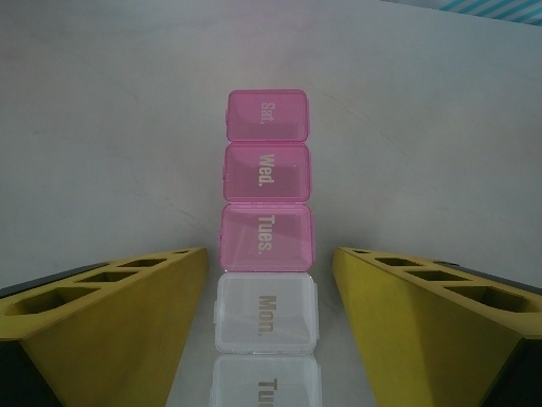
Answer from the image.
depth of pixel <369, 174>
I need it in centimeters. 9.9 centimeters
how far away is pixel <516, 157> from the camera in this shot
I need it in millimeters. 100 millimeters
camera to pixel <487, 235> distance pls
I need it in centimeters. 9.2 centimeters
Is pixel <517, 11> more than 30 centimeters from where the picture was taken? nope
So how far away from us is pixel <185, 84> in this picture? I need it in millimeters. 112 millimeters
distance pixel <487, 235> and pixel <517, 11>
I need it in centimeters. 16.5 centimeters
